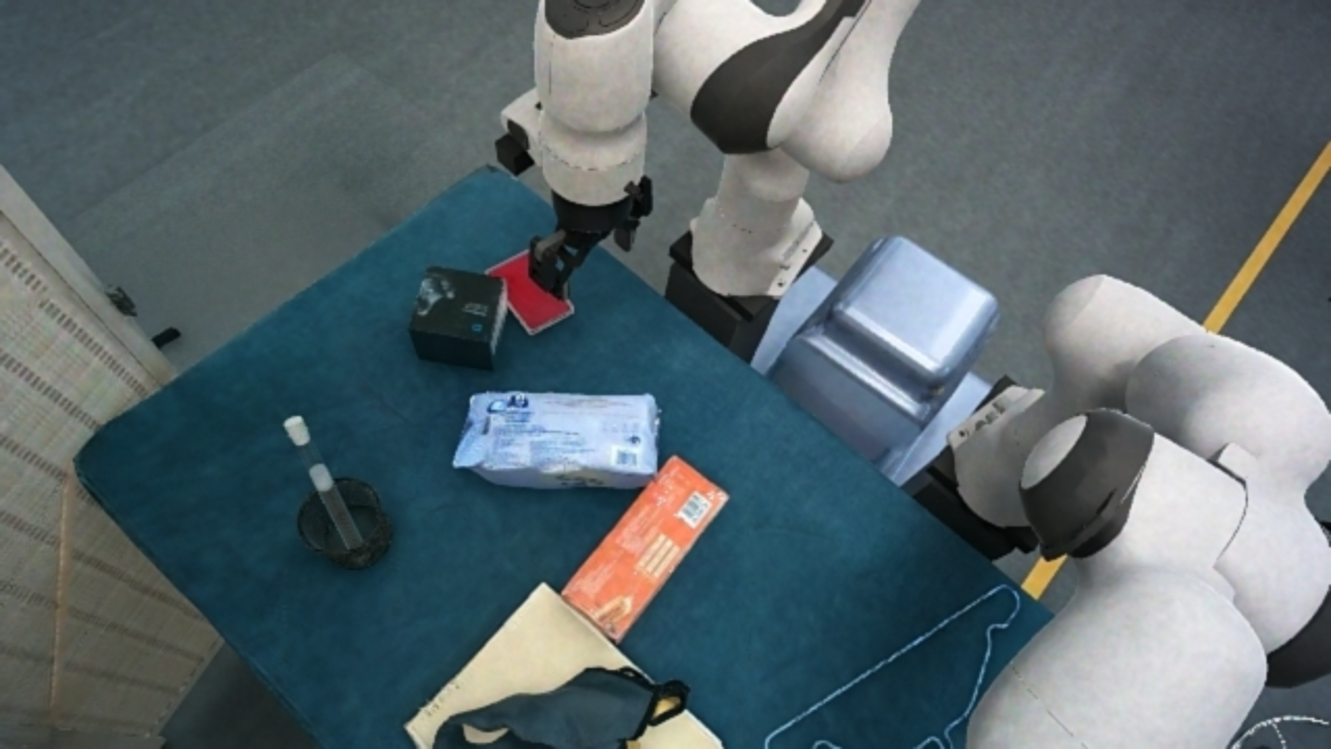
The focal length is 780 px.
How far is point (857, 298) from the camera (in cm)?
119.1
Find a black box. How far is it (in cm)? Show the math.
Pixel: (464, 319)
Edge pixels: (450, 363), (465, 270)
Size in pixels = √((465 - 450)² + (363 - 270)²) = 94 px
Actual size ≈ 12.9 cm
Depth = focal length · actual size / size in pixels = 780 · 12.9 / 94 = 107.0 cm
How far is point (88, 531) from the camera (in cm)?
105.5
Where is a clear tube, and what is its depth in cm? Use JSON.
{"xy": [317, 473], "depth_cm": 87.2}
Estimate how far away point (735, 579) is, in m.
1.007
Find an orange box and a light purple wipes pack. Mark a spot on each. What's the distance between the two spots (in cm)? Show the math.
Orange box: at (608, 602), depth ≈ 92.2 cm
Light purple wipes pack: at (570, 456), depth ≈ 94.6 cm
Offset in the image plane ≈ 17.5 cm
Depth offset = 94.6 - 92.2 = 2.4 cm
Distance = √(offset in the image plane² + depth offset²) = √(17.5² + 2.4²) = 17.7 cm
